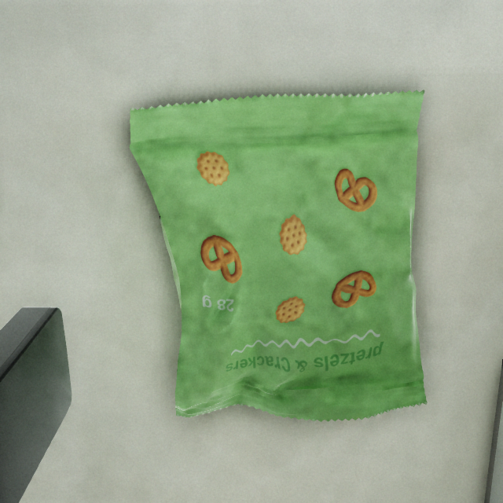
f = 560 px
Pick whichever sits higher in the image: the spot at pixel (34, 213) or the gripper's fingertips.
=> The spot at pixel (34, 213)
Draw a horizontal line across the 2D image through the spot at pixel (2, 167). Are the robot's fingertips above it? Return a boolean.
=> False
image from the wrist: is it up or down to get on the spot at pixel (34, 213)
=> up
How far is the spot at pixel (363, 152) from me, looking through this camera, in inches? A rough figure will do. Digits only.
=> 7
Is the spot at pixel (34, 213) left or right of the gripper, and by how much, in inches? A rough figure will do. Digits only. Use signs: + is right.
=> -3
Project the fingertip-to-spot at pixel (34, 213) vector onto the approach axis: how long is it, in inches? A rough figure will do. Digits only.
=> 2
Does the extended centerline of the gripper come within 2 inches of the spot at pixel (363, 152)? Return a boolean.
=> True
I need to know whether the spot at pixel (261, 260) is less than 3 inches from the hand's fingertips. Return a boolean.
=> True
